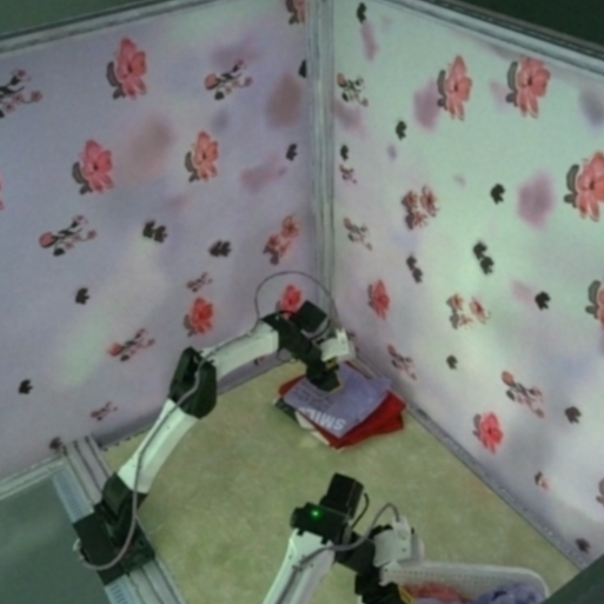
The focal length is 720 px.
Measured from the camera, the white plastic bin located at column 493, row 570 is 1.38 m away.
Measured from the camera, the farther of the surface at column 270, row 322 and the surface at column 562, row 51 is the surface at column 270, row 322.
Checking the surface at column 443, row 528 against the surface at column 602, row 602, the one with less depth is the surface at column 602, row 602.
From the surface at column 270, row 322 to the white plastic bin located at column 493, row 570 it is 0.68 m.
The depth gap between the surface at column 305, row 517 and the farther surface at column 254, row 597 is 0.40 m.
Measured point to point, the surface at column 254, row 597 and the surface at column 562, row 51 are 1.16 m apart.
